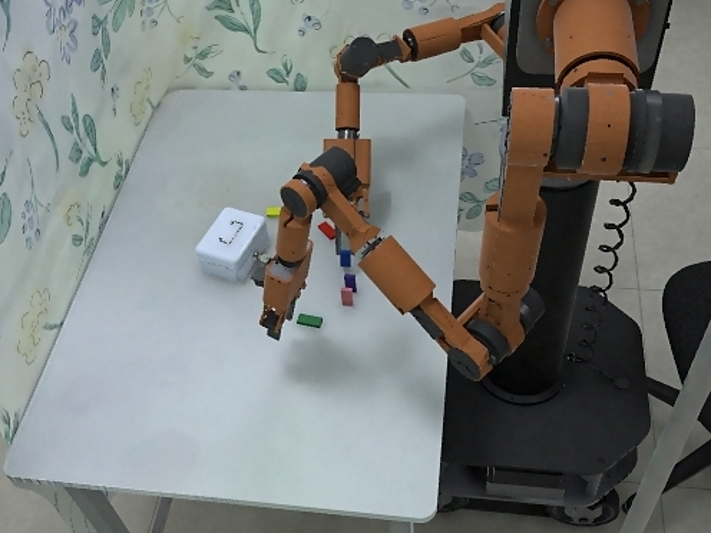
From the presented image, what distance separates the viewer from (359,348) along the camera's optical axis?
1.410 m

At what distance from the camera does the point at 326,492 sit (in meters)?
1.243

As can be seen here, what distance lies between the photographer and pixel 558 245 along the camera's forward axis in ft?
4.514

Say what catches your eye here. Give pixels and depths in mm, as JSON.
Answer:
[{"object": "white lock box", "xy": [240, 252], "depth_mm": 1489}]

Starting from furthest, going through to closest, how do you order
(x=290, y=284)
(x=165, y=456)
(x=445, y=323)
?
(x=165, y=456)
(x=290, y=284)
(x=445, y=323)

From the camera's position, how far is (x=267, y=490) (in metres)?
1.250

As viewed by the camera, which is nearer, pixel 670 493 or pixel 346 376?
pixel 346 376

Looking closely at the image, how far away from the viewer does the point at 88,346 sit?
145.2 centimetres

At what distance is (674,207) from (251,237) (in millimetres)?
1576

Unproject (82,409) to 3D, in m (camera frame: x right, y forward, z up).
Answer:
(-0.451, 1.367, -0.236)

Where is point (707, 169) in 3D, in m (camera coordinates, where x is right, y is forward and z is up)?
(1.098, 2.678, 0.301)

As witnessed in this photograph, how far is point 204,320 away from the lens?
147.3cm

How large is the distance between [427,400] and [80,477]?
0.556 m

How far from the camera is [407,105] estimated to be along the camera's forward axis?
1822 mm

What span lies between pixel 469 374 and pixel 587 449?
2.116ft

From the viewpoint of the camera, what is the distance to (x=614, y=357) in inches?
69.92

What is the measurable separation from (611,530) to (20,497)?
1441 millimetres

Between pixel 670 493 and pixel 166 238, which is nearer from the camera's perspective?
pixel 166 238
